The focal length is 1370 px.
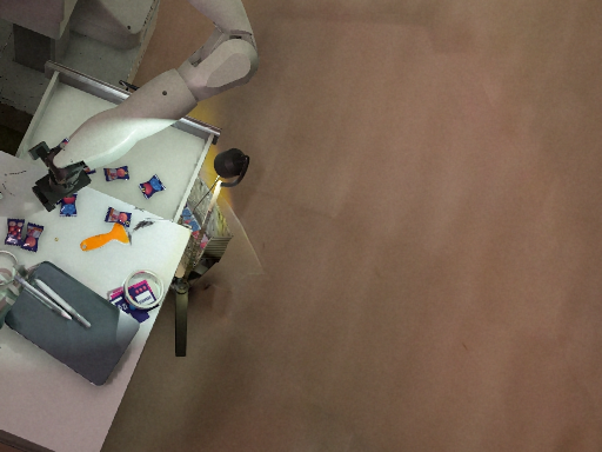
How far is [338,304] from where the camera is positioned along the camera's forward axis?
402.1 cm

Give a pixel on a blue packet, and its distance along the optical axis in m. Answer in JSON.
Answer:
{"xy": [147, 187], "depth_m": 3.322}

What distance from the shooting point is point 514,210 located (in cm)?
419.6

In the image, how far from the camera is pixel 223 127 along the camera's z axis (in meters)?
4.103

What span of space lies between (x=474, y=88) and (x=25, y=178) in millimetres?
1638

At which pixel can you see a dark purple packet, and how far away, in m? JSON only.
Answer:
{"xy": [13, 232], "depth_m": 3.141}

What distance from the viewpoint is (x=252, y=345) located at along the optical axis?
3944mm

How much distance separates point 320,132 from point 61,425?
4.726 feet

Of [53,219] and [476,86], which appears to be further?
[476,86]

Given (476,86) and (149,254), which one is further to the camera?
(476,86)

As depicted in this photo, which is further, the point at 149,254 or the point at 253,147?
the point at 253,147

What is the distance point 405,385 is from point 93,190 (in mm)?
1236

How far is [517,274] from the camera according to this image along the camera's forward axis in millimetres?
4142

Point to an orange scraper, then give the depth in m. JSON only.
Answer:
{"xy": [99, 239], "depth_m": 3.183}

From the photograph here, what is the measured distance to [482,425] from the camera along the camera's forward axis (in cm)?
400.0

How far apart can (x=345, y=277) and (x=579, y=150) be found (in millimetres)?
869

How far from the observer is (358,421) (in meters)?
3.939

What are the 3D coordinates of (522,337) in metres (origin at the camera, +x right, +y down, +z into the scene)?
(0.662, 0.332, 4.092)

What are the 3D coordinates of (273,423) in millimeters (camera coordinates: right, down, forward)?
(-79, 560, 3896)

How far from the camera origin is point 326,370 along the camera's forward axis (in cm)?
396.3
